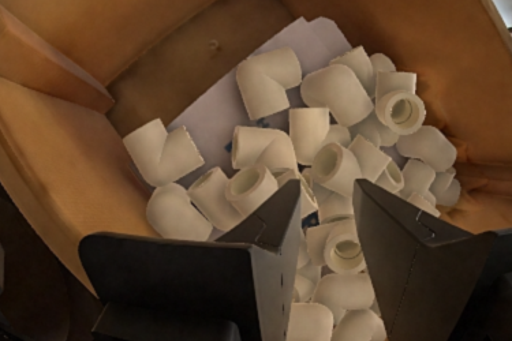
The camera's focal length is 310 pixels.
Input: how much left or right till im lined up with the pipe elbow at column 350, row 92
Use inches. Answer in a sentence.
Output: The arm's lateral step to align the jaws with the pipe elbow at column 350, row 92 is 1 inch right.
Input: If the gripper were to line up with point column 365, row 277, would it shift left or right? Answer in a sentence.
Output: Compared with the jaws, point column 365, row 277 is off to the right.
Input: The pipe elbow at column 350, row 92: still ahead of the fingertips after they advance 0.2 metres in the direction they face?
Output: Nope
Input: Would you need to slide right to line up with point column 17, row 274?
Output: Nope
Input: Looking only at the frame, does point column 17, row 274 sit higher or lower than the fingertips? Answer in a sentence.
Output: In the frame, point column 17, row 274 appears lower than the fingertips.
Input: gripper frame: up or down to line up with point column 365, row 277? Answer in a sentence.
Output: In the end effector's frame, pointing straight at point column 365, row 277 requires the gripper to move down.
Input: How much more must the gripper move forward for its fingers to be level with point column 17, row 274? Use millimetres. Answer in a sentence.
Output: For the fingertips to be even with point column 17, row 274, the arm must advance 44 millimetres.
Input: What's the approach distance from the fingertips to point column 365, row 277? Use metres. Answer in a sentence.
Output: In the pointing direction, the distance still to close between the jaws and point column 365, row 277 is 0.09 metres.
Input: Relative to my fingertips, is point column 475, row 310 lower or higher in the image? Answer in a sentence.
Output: In the image, point column 475, row 310 appears lower than the fingertips.
